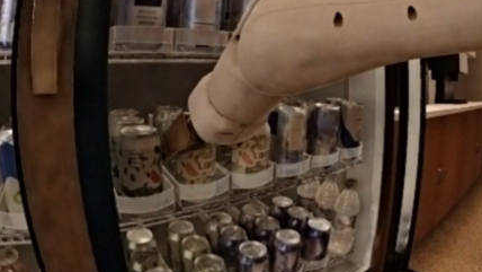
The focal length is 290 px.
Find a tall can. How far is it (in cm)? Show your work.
Pixel: (293, 132)
Edge pixels: (289, 163), (292, 106)
Size in pixels = √((292 − 289)² + (163 − 106)²) = 57 px
Physical size ≈ 11.0 cm
Depth = focal length × physical size / size in pixels = 290 × 11.0 / 57 = 56.0 cm
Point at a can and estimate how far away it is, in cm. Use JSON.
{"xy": [284, 259], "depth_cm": 55.0}
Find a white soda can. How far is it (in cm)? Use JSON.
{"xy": [139, 165], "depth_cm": 35.9}
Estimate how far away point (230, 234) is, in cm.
56.8
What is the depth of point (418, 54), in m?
0.193
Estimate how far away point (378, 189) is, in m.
0.682
